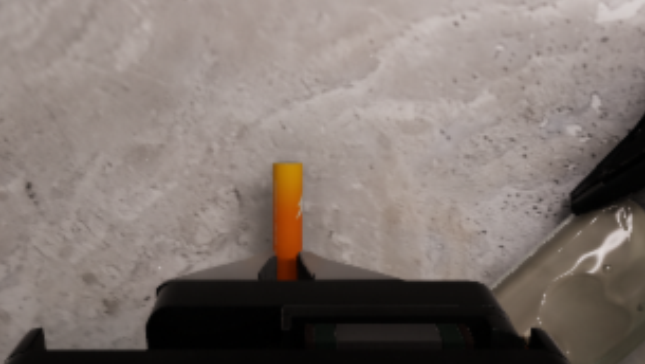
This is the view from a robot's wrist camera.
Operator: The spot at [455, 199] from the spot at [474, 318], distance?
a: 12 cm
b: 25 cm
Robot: a
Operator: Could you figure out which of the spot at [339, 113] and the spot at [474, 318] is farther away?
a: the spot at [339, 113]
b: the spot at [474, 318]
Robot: a
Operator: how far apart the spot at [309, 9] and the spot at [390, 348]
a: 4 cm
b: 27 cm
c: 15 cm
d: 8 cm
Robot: c
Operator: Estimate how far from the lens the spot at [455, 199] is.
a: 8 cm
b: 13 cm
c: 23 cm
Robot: c
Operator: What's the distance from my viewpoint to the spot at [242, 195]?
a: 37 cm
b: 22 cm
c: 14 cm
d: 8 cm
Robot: b
